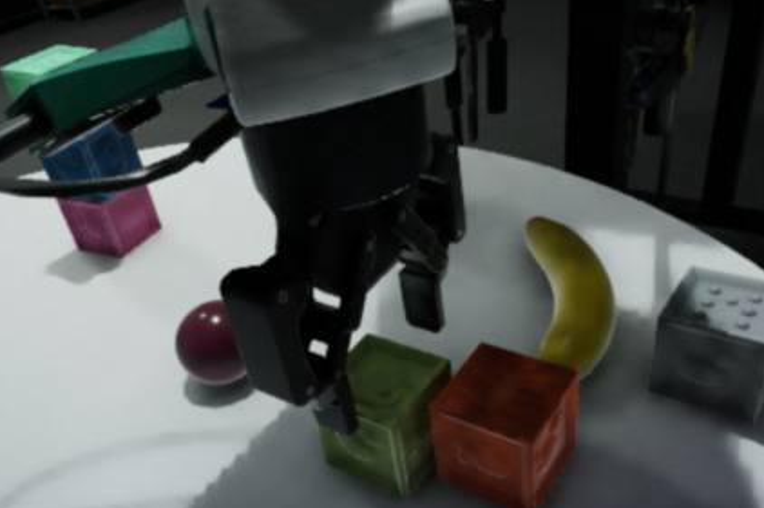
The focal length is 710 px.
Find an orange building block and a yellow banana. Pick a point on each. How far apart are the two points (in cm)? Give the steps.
Orange building block: at (524, 425), depth: about 32.1 cm
Yellow banana: at (591, 286), depth: about 42.2 cm
Offset across the image: about 9.3 cm
Depth offset = 42.2 - 32.1 = 10.1 cm
Straight-line distance = sqrt(offset across the image^2 + depth offset^2) = sqrt(9.3^2 + 10.1^2) = 13.7 cm
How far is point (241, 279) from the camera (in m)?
0.266
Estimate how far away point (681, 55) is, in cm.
62.7
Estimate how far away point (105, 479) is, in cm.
40.2
